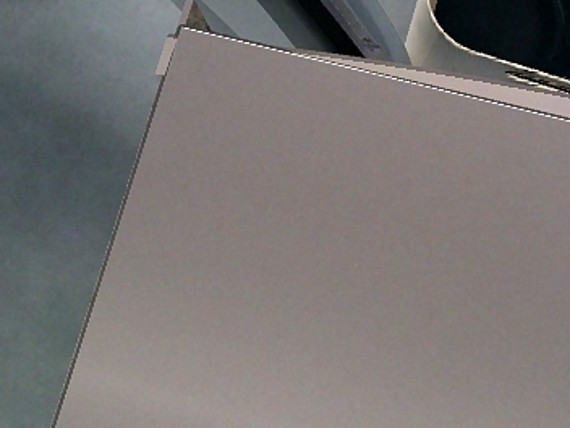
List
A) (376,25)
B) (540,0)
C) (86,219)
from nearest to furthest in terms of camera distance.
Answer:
1. (376,25)
2. (540,0)
3. (86,219)

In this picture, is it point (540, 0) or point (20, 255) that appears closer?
point (540, 0)

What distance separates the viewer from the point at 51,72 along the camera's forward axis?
2.043m

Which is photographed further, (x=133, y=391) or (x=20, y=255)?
(x=20, y=255)

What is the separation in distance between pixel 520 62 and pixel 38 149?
1.567ft

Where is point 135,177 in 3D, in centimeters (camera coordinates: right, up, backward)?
(-7.9, 1.9, -112.4)

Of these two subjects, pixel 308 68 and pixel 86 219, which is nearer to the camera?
pixel 308 68

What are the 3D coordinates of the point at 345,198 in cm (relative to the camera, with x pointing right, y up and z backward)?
(3.1, 0.8, -110.4)

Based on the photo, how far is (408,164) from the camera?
3.621 feet

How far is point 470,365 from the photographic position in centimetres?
107.3

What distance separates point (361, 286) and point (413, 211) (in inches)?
1.85

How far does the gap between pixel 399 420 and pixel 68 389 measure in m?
0.172

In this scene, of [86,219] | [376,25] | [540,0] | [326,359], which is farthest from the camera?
[86,219]

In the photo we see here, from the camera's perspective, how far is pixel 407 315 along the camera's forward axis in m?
1.084

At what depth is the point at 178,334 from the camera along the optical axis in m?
1.099

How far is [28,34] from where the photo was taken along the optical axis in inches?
80.94

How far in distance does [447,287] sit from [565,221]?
6.9 cm

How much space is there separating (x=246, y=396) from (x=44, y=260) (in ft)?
3.070

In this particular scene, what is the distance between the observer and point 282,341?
1.090m

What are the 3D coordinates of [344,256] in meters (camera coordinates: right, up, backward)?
(0.030, -0.022, -1.097)

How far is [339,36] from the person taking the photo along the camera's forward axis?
137.2 centimetres

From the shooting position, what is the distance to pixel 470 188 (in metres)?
1.096

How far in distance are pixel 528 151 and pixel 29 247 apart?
0.979 meters
